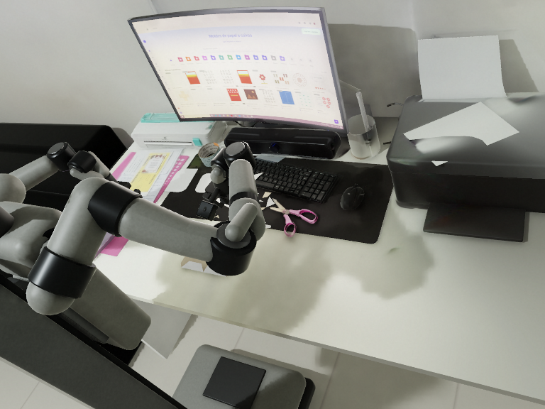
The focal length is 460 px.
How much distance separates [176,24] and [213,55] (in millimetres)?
127

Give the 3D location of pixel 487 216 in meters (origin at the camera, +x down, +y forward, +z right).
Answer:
(0.030, 1.080, 0.521)

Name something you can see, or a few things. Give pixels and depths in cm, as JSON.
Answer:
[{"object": "pink mat", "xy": [116, 246], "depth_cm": 148.8}, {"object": "black keyboard", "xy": [305, 189], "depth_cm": 134.5}, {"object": "black curved monitor", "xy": [277, 74], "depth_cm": 127.1}, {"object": "white sheet", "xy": [451, 67], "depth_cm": 115.8}, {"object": "black printer", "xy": [468, 201], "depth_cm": 111.2}, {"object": "white rounded paper panel", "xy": [174, 184], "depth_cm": 159.9}]

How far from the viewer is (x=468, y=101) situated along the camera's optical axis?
3.784 ft

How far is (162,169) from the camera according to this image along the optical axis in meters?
1.680

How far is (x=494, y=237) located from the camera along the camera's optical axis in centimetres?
104.0

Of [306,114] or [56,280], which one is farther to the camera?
[306,114]

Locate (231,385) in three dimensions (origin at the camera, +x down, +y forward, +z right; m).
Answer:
(0.645, 1.643, -0.144)

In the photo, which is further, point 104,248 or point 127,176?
point 127,176

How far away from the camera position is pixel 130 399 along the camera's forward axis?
45.60 inches

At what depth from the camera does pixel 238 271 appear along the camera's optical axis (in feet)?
2.791

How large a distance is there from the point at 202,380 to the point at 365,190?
37.72 inches

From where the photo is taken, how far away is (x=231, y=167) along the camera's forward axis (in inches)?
40.28

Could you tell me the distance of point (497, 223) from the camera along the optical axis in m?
1.060

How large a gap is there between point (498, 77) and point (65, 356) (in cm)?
118.8

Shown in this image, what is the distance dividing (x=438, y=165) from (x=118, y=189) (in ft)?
2.269

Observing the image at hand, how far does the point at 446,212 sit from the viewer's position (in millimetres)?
1129
